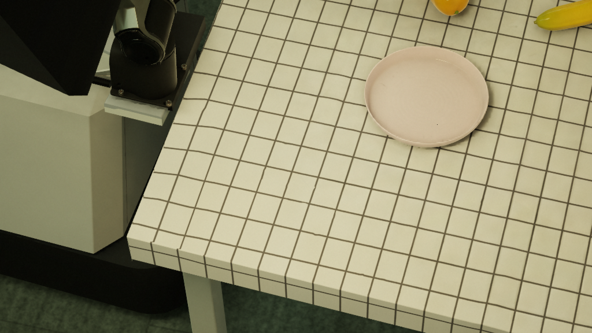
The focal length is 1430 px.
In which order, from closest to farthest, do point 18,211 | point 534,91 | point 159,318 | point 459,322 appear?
point 459,322, point 534,91, point 18,211, point 159,318

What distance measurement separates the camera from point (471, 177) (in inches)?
81.15

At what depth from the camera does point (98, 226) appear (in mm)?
2606

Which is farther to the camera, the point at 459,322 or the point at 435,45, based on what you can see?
the point at 435,45

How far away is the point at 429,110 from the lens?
83.87 inches

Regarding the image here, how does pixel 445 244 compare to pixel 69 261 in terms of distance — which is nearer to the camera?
pixel 445 244

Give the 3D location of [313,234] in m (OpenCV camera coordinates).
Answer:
(0.025, 0.095, 2.010)

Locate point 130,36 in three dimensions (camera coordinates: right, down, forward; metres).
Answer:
(-0.230, -0.182, 1.997)

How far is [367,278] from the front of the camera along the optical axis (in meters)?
1.97

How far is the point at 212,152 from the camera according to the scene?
2097 millimetres

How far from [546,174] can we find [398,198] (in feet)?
0.72

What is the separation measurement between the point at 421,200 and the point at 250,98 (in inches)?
12.25

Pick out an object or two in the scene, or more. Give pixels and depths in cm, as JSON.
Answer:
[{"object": "yellow banana", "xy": [559, 17], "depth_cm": 219.2}, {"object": "pink plate", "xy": [449, 92], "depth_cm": 214.8}]

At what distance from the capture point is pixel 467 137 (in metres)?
2.10

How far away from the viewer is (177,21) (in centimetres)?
221.6

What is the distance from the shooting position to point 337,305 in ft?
6.54

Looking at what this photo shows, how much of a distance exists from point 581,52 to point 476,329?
0.51 meters

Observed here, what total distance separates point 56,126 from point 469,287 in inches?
33.26
